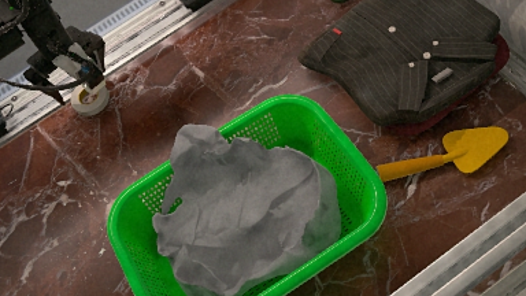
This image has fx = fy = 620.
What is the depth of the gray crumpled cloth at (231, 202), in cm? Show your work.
Actual span ≈ 27.0 cm
Endpoints: (157, 250), (306, 155)
Span in the image = √((306 - 157)² + (250 - 155)²) = 177 px
Distance from the camera = focal length × actual span / span in the image = 620 × 27.0 / 177 = 94.6 cm
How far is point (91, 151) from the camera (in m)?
1.120
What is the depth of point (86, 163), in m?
1.108
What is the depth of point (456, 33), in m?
1.017
